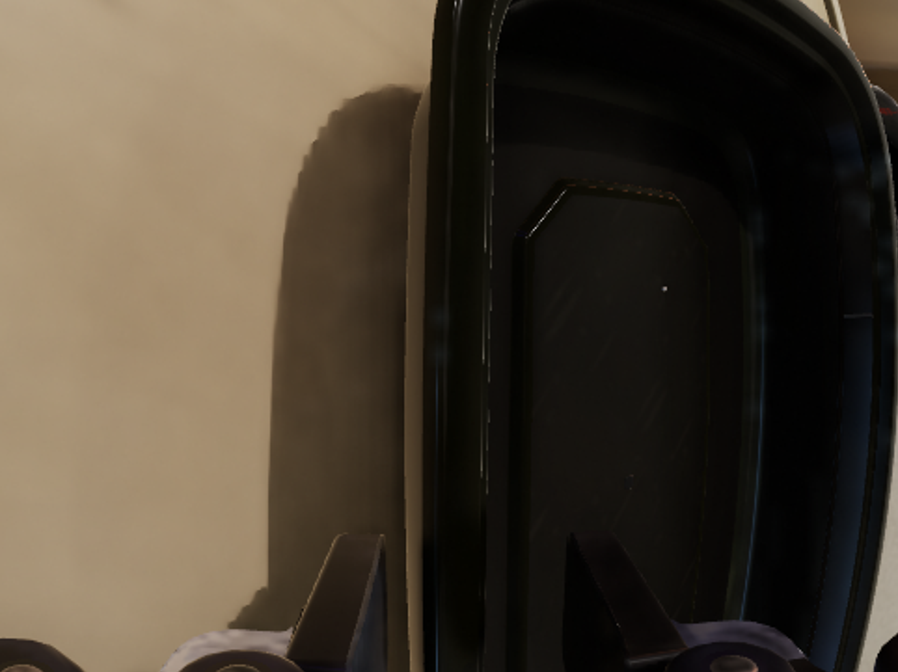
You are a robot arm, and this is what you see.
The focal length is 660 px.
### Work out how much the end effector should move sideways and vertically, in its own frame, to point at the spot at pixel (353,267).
left by 0.020 m, then up by 0.048 m

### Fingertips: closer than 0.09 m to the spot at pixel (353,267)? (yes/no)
yes

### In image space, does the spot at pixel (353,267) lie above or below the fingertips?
above

